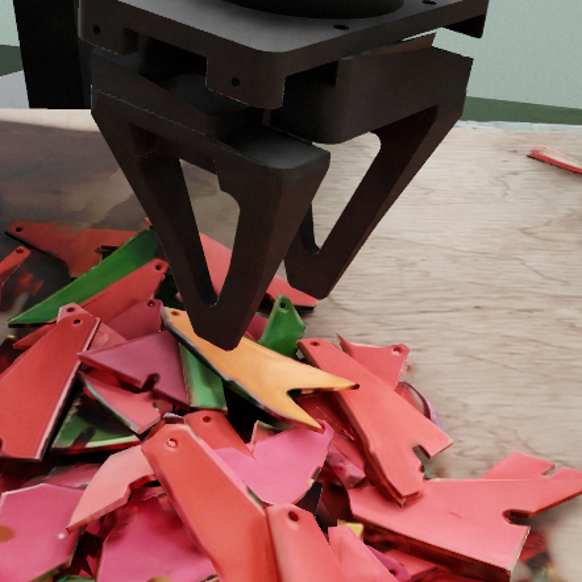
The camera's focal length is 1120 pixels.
What depth would a depth sensor at the camera report for the spot at <479, 20>, in m?
=> The depth is 0.323 meters.
Less than 0.73 meters from the camera: is that where the spot at <107, 387> is?
=> yes
Depth estimate for the spot at <128, 306>, please. [m]
=> It's about 0.394 meters away.
Which is nearer to us in this shot, the spot at <123, 400> or the spot at <568, 112>?
=> That's the spot at <123, 400>.
How far are the spot at <102, 532> and the spot at <117, 357> from each other, in m?
=> 0.064 meters or so.
How far off is the spot at <102, 532> from whoever took this picture, in m?
=> The spot at <102, 532> sits about 0.306 meters away.
